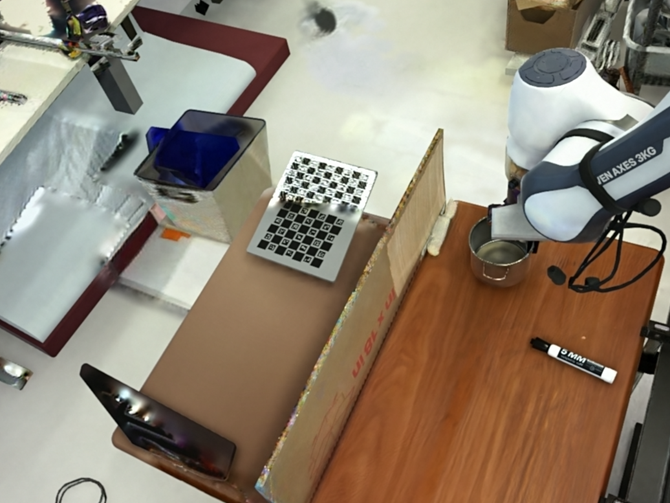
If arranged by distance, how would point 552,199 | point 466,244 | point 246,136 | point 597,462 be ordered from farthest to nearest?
1. point 246,136
2. point 466,244
3. point 597,462
4. point 552,199

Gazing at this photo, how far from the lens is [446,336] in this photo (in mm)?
1034

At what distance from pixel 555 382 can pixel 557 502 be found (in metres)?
0.166

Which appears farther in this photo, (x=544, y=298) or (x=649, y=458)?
(x=544, y=298)

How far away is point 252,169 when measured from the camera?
83.64 inches

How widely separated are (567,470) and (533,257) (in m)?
0.339

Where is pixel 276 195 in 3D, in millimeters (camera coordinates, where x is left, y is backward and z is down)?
(121, -1361, -114)

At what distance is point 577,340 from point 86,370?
2.824 ft

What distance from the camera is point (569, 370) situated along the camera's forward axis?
975 mm

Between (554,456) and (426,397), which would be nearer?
(554,456)

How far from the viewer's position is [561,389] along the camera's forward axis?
3.155ft

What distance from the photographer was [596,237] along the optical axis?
0.702 meters

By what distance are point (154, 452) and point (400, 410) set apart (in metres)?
0.439

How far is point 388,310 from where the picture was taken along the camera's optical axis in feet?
3.463

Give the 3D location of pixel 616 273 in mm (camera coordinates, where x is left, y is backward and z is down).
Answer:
(-435, -1050, 34)

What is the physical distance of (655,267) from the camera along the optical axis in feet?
3.429

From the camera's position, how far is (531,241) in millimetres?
990
